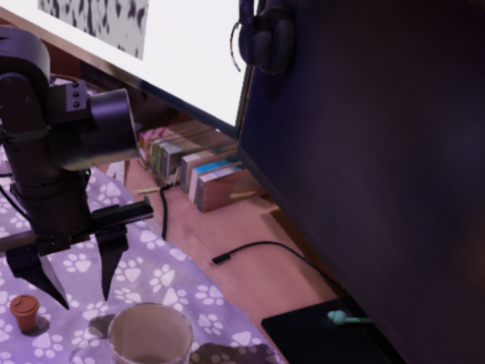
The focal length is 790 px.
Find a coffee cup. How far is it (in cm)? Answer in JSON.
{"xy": [143, 358], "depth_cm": 89.0}
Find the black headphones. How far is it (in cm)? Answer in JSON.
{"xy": [269, 29], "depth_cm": 86.3}
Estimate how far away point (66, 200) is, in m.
0.691
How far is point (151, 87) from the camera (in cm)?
109.8
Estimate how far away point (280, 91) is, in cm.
91.4
